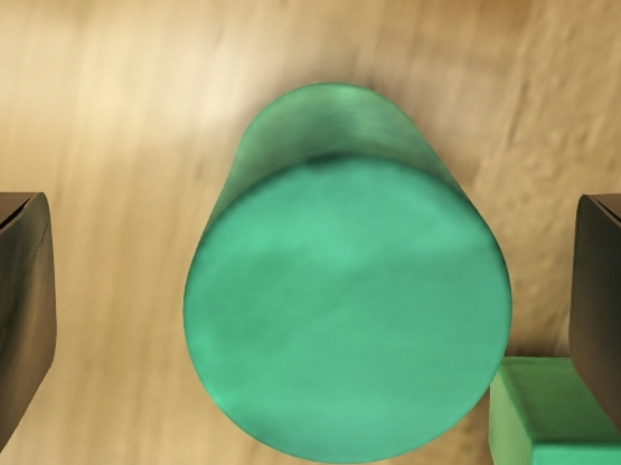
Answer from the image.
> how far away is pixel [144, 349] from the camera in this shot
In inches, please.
About 7.7 in.
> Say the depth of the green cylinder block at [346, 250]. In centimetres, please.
About 11.2 cm.
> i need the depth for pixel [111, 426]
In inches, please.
About 7.8 in.
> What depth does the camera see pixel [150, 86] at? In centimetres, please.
About 18.1 cm.
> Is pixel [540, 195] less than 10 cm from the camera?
No.
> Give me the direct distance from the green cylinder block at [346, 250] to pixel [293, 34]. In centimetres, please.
About 7.8 cm.
